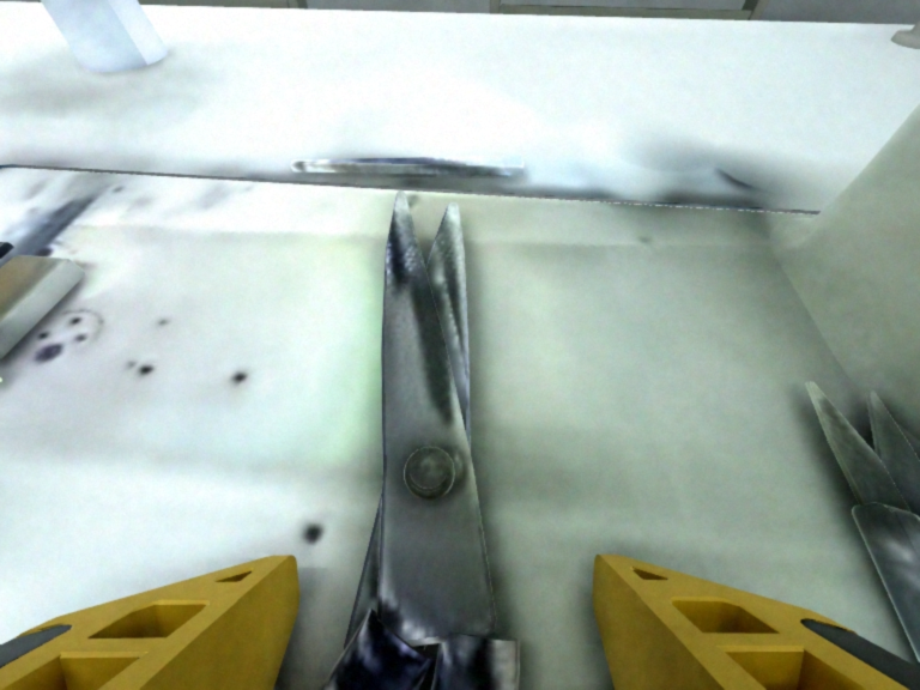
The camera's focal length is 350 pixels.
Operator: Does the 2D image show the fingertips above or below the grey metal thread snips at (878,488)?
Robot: below
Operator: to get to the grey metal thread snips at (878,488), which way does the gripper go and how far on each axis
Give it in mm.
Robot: 109 to the right, then 12 up, then 13 forward
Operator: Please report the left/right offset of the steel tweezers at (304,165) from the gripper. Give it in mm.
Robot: 75 to the left
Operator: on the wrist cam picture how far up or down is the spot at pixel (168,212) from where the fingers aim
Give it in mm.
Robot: 94 up
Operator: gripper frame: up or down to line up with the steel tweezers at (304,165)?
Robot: up
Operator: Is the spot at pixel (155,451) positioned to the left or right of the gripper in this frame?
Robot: left
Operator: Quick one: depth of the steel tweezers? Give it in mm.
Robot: 179
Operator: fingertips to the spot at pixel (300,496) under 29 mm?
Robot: no
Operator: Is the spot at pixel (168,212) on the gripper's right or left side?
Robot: left
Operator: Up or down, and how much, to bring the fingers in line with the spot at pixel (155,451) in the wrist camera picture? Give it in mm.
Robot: 16 up
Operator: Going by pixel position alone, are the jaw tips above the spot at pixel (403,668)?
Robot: yes
